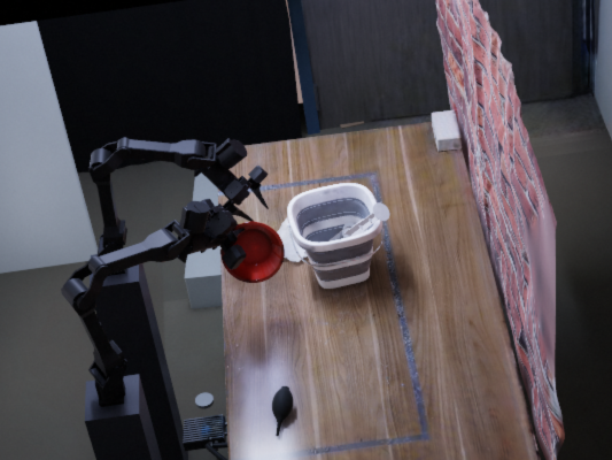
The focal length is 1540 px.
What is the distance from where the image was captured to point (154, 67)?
580.4 cm

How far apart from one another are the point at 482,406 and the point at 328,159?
3.603 ft

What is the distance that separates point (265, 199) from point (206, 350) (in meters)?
0.966

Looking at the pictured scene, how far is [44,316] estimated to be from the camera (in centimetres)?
550.8

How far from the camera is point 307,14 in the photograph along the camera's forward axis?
5.775 meters

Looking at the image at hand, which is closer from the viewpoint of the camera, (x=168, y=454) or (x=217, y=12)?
(x=168, y=454)

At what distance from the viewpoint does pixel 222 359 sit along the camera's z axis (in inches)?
206.54

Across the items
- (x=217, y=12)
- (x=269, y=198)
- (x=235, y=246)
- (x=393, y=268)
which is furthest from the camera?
(x=217, y=12)

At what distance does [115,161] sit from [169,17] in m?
1.681

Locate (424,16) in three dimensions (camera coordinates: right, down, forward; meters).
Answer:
(0.449, -0.808, 5.839)

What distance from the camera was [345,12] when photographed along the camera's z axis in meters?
5.786

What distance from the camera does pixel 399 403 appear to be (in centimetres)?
383.4

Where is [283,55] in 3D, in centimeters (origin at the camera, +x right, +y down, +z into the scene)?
(-8.7, -65.8, 582.4)

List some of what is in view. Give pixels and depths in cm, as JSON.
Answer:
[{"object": "white power outlet box", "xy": [448, 139], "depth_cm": 453.8}, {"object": "black air blower bulb", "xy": [278, 408], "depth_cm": 380.9}]

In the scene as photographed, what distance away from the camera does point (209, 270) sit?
536.8 cm

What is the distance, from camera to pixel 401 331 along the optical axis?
4021mm

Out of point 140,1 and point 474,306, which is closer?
point 140,1

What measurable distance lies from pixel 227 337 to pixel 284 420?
0.344 meters
